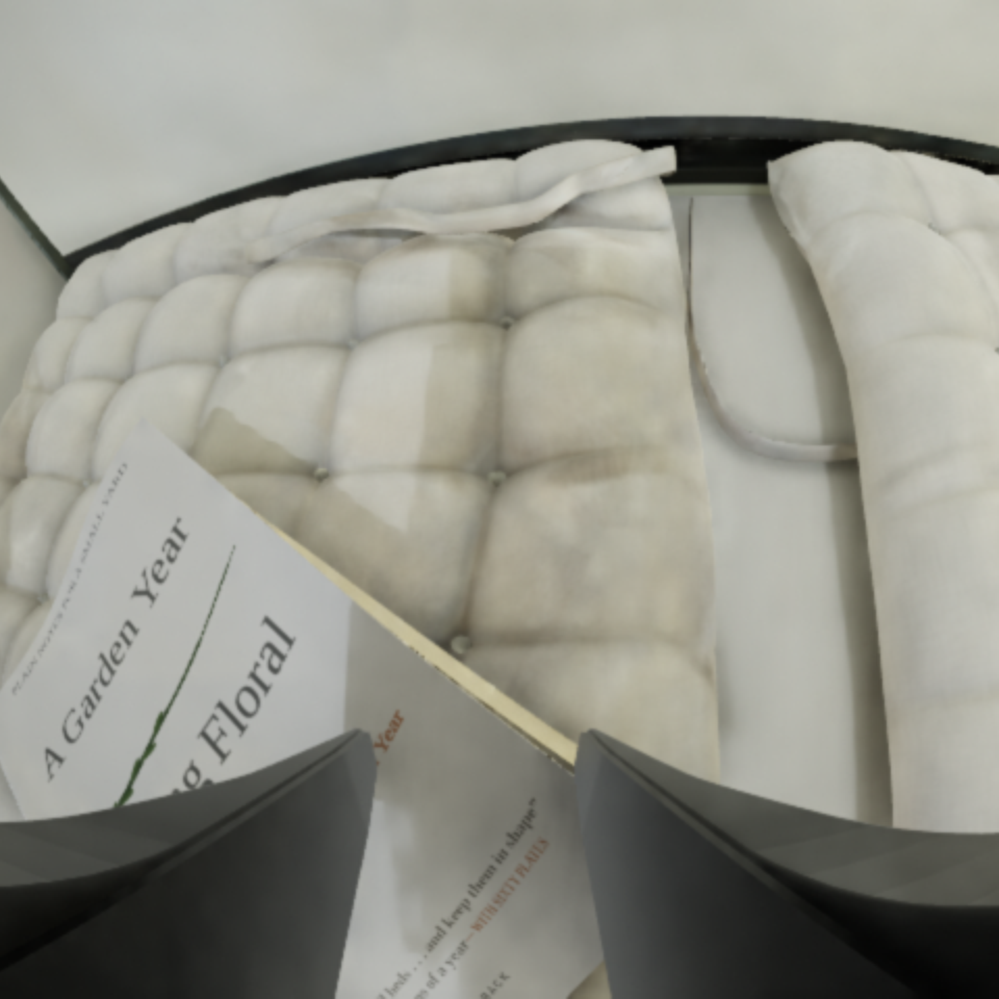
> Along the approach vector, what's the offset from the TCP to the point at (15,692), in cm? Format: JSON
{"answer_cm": 4.8}
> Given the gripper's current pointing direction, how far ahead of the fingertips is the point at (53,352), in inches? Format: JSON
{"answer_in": 9.7}
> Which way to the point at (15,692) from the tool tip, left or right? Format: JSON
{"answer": "left"}
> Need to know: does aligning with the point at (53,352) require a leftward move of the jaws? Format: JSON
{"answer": true}
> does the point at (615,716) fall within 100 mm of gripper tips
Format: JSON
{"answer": true}
